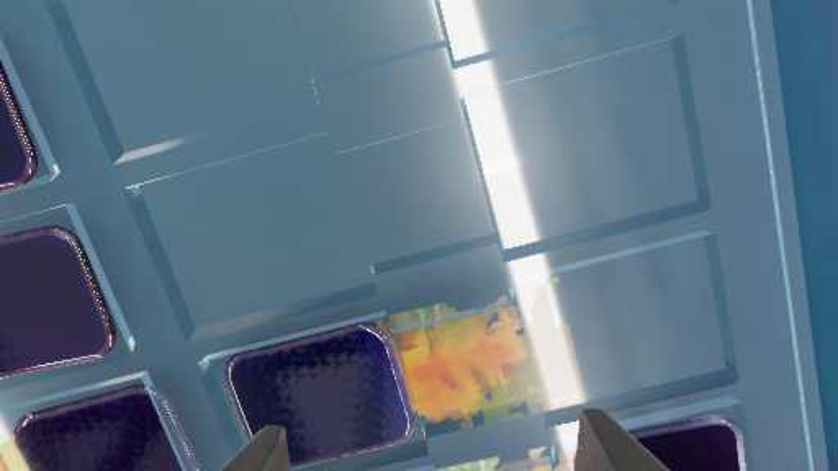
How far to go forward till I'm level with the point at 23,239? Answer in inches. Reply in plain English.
Only counting the approach direction, the point at 23,239 is forward of the fingertip plane by 2.4 in.
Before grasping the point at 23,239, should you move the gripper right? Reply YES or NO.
NO
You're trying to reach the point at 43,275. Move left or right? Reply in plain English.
In this image, the point at 43,275 sits on the gripper's left.
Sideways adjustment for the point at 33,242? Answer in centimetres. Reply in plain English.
The left-right offset of the point at 33,242 with respect to the end effector is 8.7 cm to the left.
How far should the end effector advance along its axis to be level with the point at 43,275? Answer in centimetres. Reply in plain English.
In the gripper's forward direction, the gap from the tips to the point at 43,275 measures 6.0 cm.
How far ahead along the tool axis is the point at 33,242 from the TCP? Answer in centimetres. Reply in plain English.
The approach-axis offset between the TCP and the point at 33,242 is 6.1 cm.
